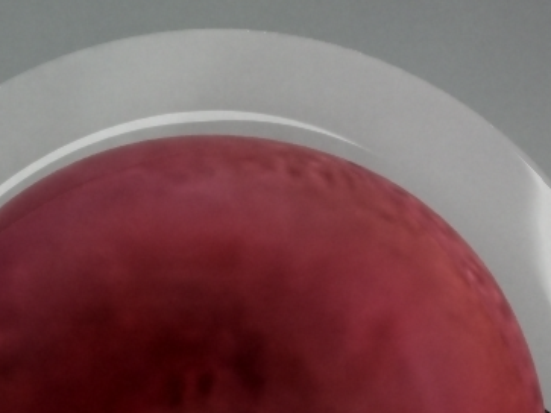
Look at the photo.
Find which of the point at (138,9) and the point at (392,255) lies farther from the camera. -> point at (138,9)
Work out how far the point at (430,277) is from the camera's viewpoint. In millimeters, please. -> 66
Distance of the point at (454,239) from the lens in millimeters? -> 73
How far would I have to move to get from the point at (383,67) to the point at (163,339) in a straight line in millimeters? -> 89
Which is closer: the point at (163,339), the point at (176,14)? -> point at (163,339)
